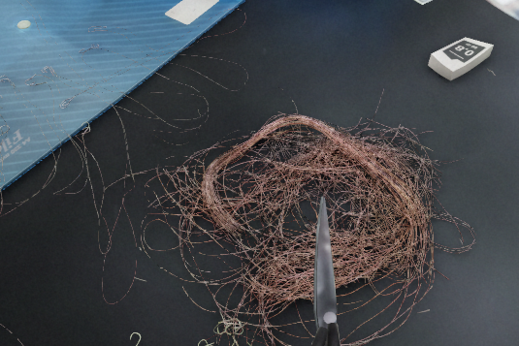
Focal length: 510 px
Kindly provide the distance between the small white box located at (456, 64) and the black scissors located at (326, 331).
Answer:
about 32.6 centimeters
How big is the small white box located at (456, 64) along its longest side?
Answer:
about 6.0 centimeters
